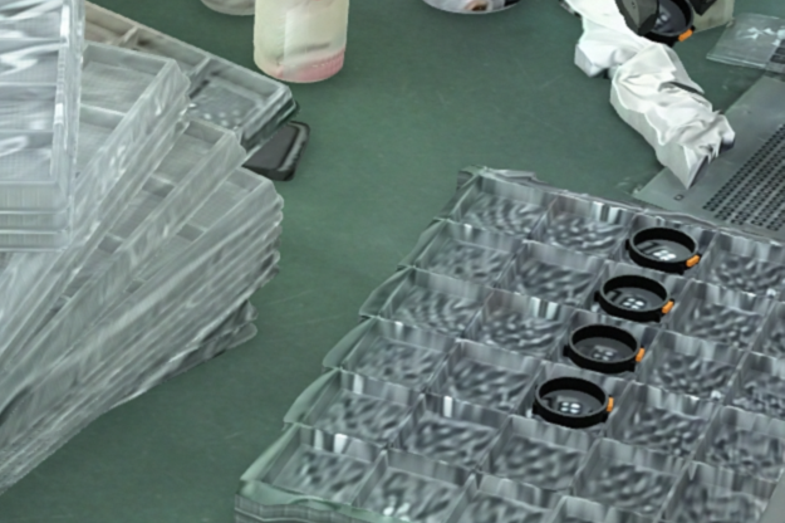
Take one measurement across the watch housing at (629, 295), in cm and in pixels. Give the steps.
True size: about 5.0 cm
Opposite edges: (599, 288), (671, 306)
Size in the image = sqrt((671 - 599)^2 + (306 - 288)^2) = 74 px
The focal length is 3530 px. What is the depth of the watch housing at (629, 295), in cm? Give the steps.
Depth = focal length * true size / size in the image = 3530 * 5.0 / 74 = 238.5 cm
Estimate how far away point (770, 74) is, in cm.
268.5
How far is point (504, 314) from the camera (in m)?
2.336
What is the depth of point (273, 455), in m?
2.165
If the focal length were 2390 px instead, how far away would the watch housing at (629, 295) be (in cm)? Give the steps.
Depth = focal length * true size / size in the image = 2390 * 5.0 / 74 = 161.5 cm
